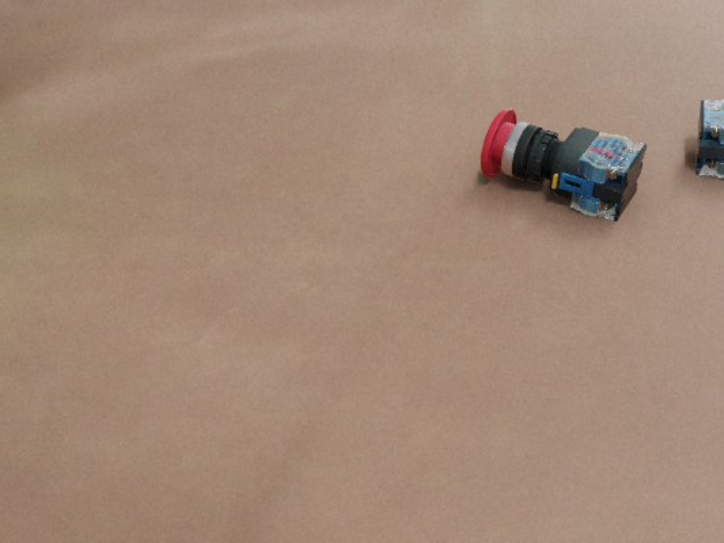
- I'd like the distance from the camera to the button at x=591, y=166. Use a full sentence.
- In this image, the depth of the button at x=591, y=166 is roughly 487 millimetres.
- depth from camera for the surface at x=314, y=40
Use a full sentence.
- The picture puts the surface at x=314, y=40 at a depth of 702 millimetres.
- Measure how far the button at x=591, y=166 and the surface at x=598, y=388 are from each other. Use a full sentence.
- The estimated distance from the surface at x=598, y=388 to the button at x=591, y=166 is 134 millimetres.
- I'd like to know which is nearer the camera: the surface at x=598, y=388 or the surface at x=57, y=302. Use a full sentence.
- The surface at x=598, y=388 and the surface at x=57, y=302 differ in depth, and the closer of them is the surface at x=598, y=388.
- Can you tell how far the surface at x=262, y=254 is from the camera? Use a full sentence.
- In camera coordinates, the surface at x=262, y=254 has a depth of 486 millimetres.
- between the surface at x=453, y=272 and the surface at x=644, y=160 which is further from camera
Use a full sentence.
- From the camera's viewpoint, the farther of the surface at x=453, y=272 and the surface at x=644, y=160 is the surface at x=644, y=160.
